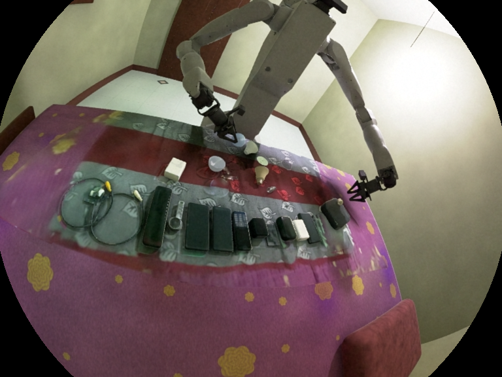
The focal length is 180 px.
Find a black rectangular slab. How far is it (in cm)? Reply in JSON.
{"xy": [196, 237], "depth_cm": 41.6}
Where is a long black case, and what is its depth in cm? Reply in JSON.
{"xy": [157, 211], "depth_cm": 40.1}
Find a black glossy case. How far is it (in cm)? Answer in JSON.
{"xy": [290, 235], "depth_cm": 53.9}
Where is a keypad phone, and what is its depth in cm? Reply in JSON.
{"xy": [242, 225], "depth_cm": 50.4}
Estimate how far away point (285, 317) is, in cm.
38.4
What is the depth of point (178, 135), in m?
0.637
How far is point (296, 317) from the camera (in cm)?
39.5
